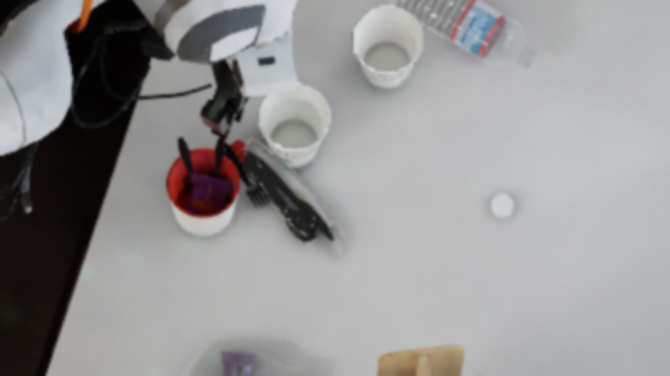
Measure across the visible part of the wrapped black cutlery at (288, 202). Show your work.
Real span ≈ 5.0 cm
Edges: (278, 211), (309, 186)
Span in pixels = √((309 − 278)² + (211 − 186)²) = 40 px
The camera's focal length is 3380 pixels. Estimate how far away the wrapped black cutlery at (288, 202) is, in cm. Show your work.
Depth = focal length × real span ÷ span in pixels = 3380 × 5.0 ÷ 40 = 422.5 cm
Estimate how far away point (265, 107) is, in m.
4.134
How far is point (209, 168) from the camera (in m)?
4.152
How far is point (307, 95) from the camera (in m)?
4.146
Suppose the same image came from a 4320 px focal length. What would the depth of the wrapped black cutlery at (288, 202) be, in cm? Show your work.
Depth = focal length × real span ÷ span in pixels = 4320 × 5.0 ÷ 40 = 540.0 cm
